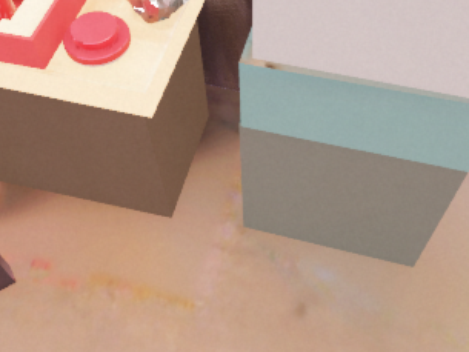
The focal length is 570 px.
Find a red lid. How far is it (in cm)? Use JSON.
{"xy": [94, 28], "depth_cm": 79.3}
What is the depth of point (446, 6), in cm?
59.1
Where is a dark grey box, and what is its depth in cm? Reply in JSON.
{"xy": [371, 214], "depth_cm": 96.0}
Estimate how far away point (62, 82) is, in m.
0.800
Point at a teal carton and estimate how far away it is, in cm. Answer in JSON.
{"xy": [452, 117], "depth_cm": 71.0}
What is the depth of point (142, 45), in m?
0.819
